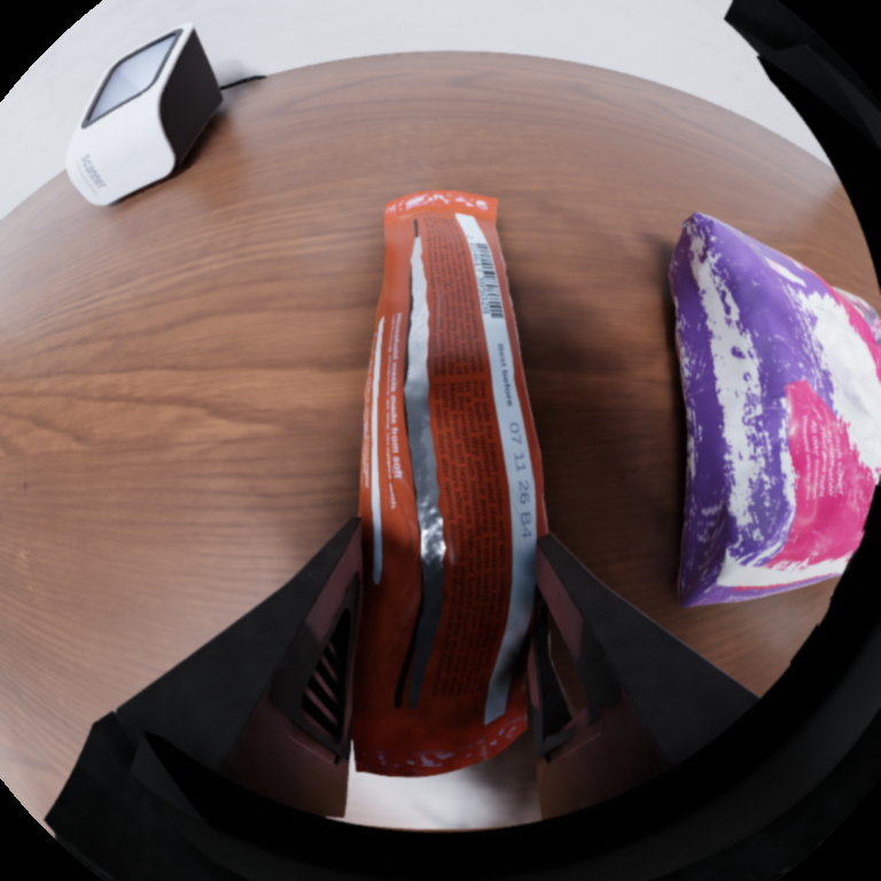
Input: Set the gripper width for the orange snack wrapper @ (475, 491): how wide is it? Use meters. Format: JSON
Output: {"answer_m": 0.046}
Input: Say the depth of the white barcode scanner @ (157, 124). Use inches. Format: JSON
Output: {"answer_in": 5.0}
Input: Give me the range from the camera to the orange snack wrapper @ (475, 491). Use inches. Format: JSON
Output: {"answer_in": 3.3}
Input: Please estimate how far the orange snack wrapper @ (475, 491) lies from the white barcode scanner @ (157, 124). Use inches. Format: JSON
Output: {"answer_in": 10.7}
